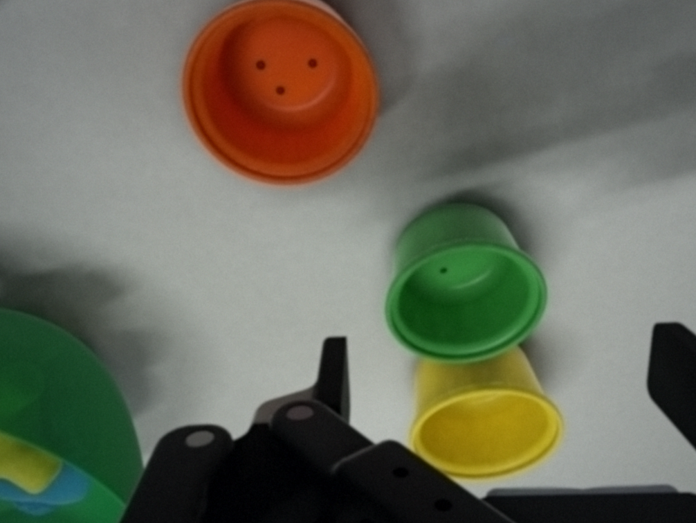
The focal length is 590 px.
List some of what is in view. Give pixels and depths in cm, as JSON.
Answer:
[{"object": "small orange cup", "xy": [310, 89], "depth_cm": 19.0}, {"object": "small green cup", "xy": [449, 265], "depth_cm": 23.7}]

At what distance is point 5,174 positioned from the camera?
210 millimetres

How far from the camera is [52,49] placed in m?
0.182

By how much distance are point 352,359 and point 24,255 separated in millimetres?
144

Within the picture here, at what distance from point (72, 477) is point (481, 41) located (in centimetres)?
22.9

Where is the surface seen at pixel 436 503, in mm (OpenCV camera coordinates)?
(12, 34, 82)

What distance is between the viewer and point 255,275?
0.789 ft

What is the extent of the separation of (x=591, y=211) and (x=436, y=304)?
0.226 feet

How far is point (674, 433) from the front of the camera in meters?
0.313

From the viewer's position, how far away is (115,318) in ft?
0.836

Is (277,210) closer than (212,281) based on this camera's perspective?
Yes

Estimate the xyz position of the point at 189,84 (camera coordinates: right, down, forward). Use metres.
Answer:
(-0.043, -0.048, 0.160)

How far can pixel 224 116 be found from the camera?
0.586 feet

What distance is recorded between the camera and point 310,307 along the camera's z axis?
25.2 cm

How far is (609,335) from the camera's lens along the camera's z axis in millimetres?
266

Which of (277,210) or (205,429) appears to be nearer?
(205,429)

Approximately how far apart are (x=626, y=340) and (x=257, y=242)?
0.172m
